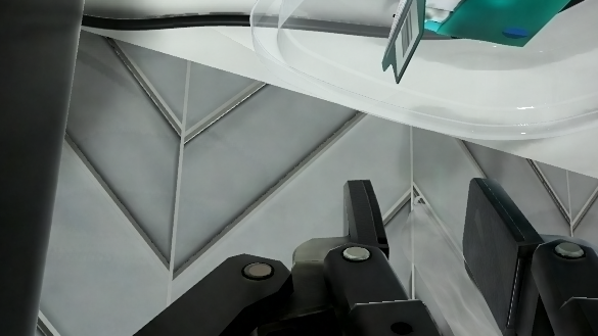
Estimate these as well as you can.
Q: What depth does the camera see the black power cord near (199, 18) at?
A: 30.2 cm
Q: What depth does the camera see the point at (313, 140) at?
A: 38.0 cm
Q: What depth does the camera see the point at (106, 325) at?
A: 29.5 cm
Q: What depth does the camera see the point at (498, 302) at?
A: 14.4 cm
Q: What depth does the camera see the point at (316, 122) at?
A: 38.4 cm
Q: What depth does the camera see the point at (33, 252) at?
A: 16.3 cm
